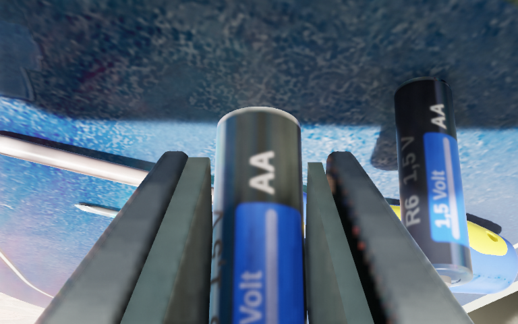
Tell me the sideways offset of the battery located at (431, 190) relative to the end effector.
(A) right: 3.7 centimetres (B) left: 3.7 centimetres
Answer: A
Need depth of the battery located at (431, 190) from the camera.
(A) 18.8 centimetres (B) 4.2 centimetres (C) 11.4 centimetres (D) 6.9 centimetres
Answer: C
